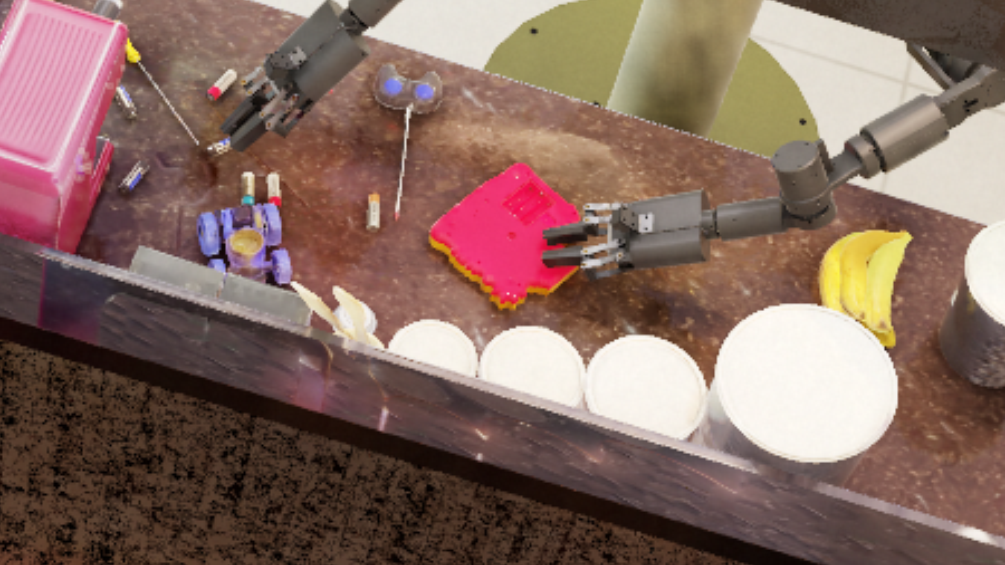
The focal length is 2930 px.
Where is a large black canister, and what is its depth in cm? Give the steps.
Pixel: (820, 360)
Edges: (716, 382), (897, 382)
Apparent size = 897 - 716 = 181 px
Physical size ~ 22.3 cm
Distance = focal length * physical size / apparent size = 2930 * 22.3 / 181 = 361.0 cm
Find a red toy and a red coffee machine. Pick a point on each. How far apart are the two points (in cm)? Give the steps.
Red toy: pixel (496, 240), depth ~ 374.6 cm
Red coffee machine: pixel (34, 65), depth ~ 342.2 cm
Difference in the image plane ~ 57.1 cm
Depth difference = 374.6 - 342.2 = 32.4 cm
Total distance = sqrt(difference in the image plane**2 + depth difference**2) = sqrt(57.1**2 + 32.4**2) = 65.7 cm
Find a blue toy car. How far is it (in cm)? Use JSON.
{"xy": [240, 231], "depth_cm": 365.8}
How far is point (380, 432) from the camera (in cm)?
363.4
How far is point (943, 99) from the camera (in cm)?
362.9
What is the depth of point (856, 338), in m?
3.526
